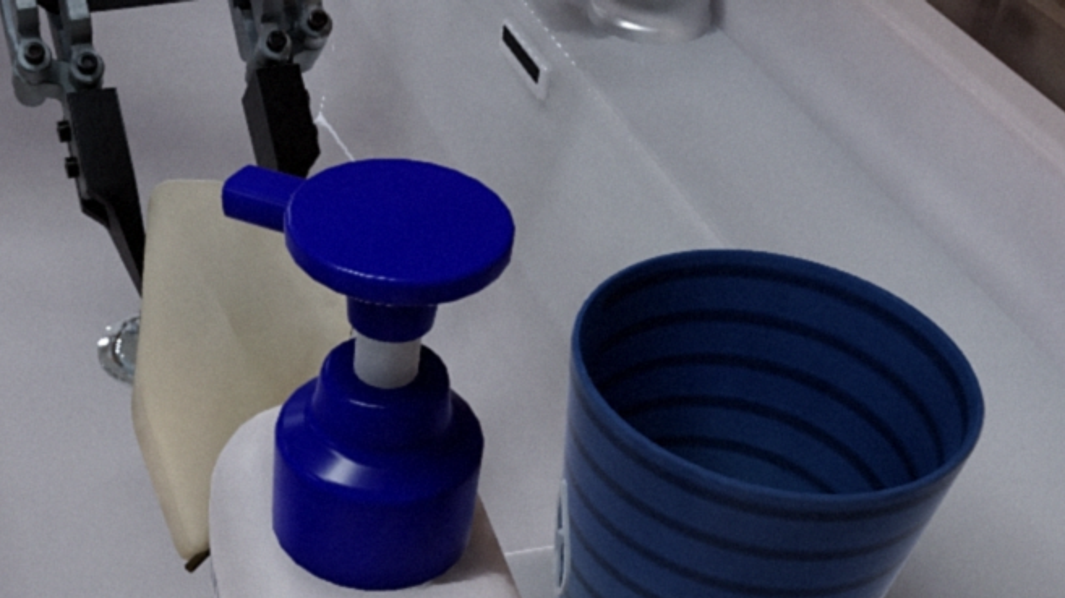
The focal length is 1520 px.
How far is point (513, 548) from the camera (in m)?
0.593
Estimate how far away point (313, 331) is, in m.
0.384
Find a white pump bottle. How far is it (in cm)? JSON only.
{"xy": [346, 511], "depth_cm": 21.0}
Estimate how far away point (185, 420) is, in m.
0.355
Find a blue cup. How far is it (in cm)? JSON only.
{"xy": [762, 496], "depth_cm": 27.8}
